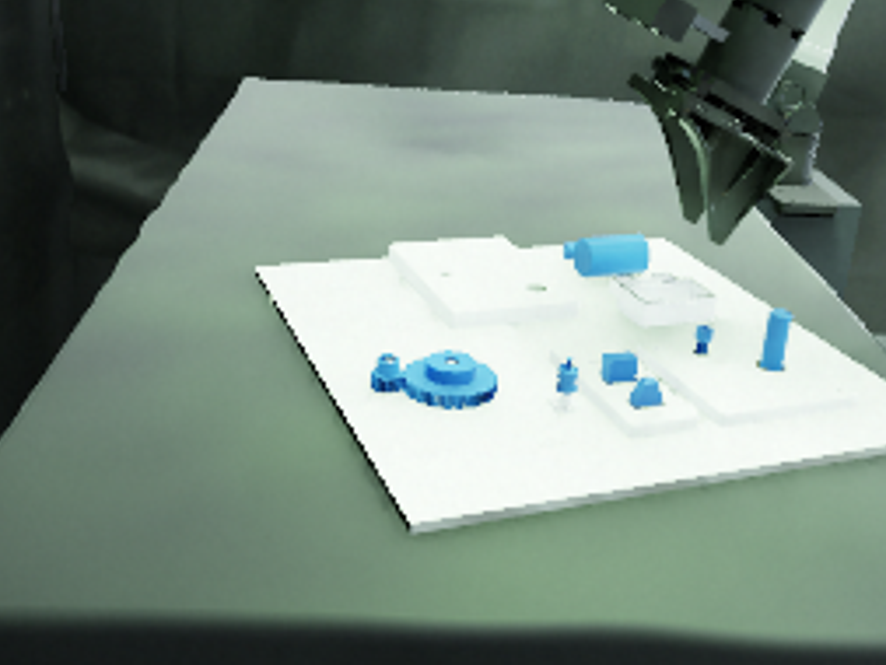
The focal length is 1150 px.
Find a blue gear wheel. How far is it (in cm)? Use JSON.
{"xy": [432, 369], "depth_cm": 73.3}
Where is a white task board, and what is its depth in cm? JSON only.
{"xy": [478, 288], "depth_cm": 88.4}
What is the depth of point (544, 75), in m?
2.228
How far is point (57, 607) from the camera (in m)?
0.522
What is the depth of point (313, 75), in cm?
219.4
